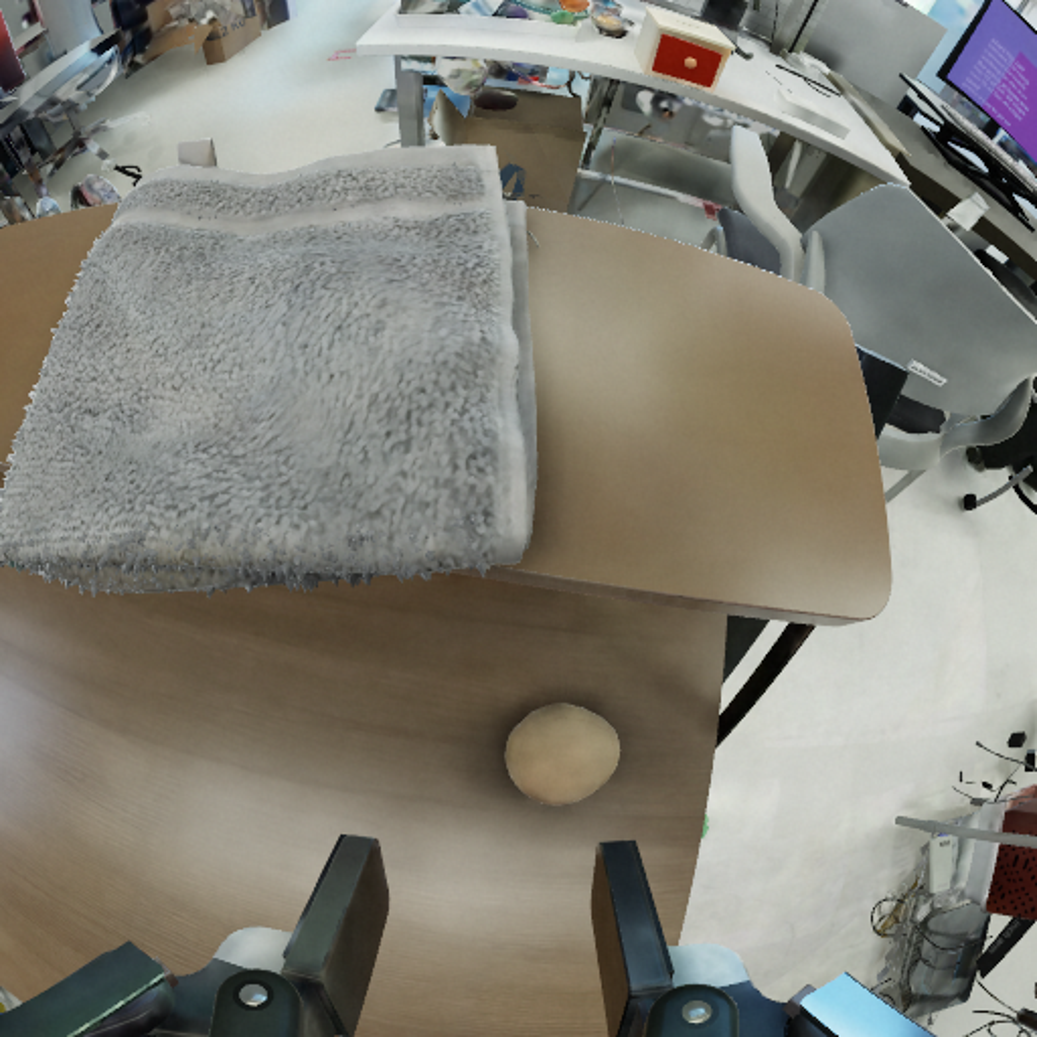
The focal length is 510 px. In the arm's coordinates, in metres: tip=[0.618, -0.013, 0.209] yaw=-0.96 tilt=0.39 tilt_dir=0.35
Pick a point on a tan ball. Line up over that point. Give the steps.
Tan ball: pixel (574, 762)
Spot straight below the gripper: (471, 758)
Gap right in the picture ≈ 0.043 m
Gap up in the picture ≈ 0.004 m
Picture right, in the arm's axes = (cos(yaw), sin(yaw)) = (cos(-0.96), sin(-0.96)) = (0.574, -0.819)
Picture up, in the arm's axes = (-sin(yaw), cos(yaw)) = (0.819, 0.574)
Move = gap right × picture right + gap up × picture up = 0.043 × (0.574, -0.819) + 0.004 × (0.819, 0.574) = (0.028, -0.033) m
New position = tip + move = (0.618, -0.013) + (0.028, -0.033) = (0.646, -0.046) m
Distance to move = √(0.028² + (-0.033)²) = 0.043 m
Lined up to begin with (within 0.02 m)? 0.043 ≥ 0.02, so no
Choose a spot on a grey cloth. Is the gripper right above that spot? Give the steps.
Grey cloth: pixel (229, 377)
Spot straight below the gripper: (471, 758)
Gap right in the picture ≈ -0.075 m
Gap up in the picture ≈ 0.118 m
Picture right, in the arm's axes = (cos(yaw), sin(yaw)) = (cos(-0.96), sin(-0.96)) = (0.574, -0.819)
Picture up, in the arm's axes = (-sin(yaw), cos(yaw)) = (0.819, 0.574)
Move = gap right × picture right + gap up × picture up = -0.075 × (0.574, -0.819) + 0.118 × (0.819, 0.574) = (0.054, 0.129) m
New position = tip + move = (0.618, -0.013) + (0.054, 0.129) = (0.672, 0.116) m
Distance to move = √(0.054² + 0.129²) = 0.140 m
Lined up (within 0.02 m)? 0.140 ≥ 0.02, so no
